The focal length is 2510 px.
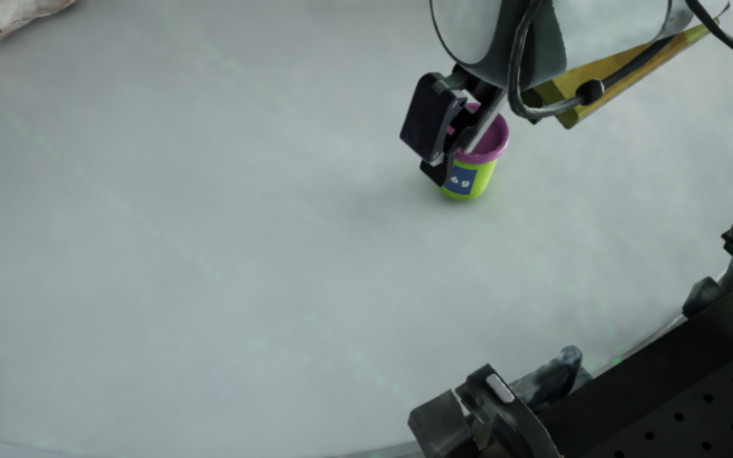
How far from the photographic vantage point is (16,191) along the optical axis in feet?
5.506

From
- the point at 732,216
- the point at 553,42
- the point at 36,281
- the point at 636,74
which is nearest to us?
the point at 553,42

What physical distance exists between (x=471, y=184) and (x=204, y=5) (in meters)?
0.247

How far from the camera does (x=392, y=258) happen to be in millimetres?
1689

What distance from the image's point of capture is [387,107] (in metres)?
1.771

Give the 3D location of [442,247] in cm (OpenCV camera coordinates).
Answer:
(5.1, 1.3, 170.1)

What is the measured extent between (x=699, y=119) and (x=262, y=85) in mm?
316

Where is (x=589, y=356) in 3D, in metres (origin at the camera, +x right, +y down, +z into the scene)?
(0.148, 0.084, 1.663)

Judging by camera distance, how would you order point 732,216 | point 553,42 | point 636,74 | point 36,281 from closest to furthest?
point 553,42
point 636,74
point 36,281
point 732,216

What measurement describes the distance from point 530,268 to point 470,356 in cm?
8.8

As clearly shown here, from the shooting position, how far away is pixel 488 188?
1738 millimetres

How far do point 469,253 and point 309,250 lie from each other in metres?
0.109

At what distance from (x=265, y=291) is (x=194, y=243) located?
6.0 centimetres

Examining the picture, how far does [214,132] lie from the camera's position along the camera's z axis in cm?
173.4

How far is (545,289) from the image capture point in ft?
5.550

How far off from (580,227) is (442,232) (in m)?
0.098

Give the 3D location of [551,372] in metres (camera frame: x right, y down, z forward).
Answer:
(0.114, 0.089, 1.552)

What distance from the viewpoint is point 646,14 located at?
4.618 ft

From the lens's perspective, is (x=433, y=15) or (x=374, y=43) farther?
(x=374, y=43)

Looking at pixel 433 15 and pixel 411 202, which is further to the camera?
pixel 411 202

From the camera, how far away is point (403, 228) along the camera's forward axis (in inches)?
67.17

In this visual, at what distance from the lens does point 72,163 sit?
1.699 meters
